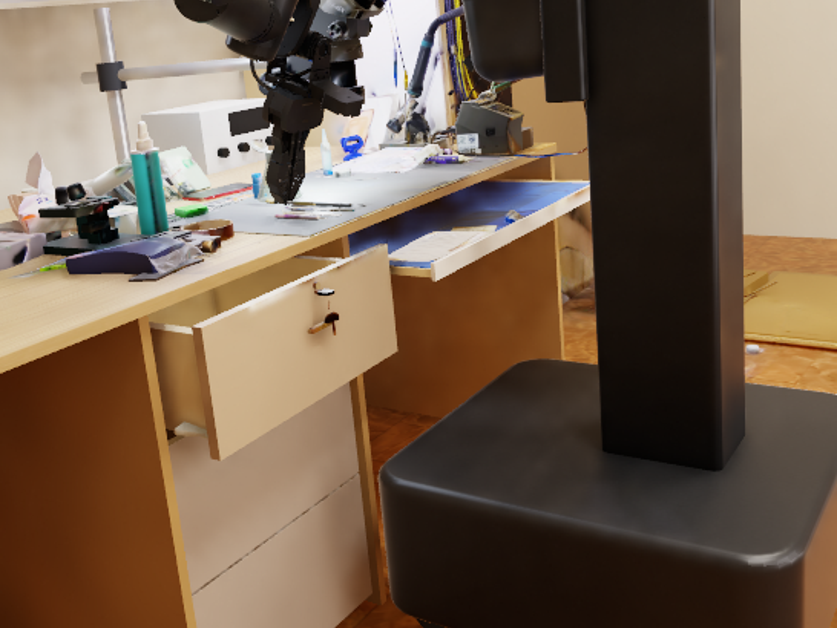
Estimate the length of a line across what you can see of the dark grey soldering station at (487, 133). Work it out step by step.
True span ≈ 12.9 cm
Opposite edges: (470, 154), (511, 108)
Span in the image = sqrt((511 - 470)^2 + (154 - 108)^2) = 62 px
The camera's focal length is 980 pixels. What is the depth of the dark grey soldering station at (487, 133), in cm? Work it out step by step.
Depth = focal length * true span / span in the image = 980 * 12.9 / 62 = 203.9 cm
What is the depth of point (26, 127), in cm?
210.4
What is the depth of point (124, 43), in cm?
230.7
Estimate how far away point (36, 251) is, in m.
1.533
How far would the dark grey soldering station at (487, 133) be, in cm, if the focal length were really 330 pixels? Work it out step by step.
Depth = focal length * true span / span in the image = 330 * 12.9 / 62 = 68.7 cm
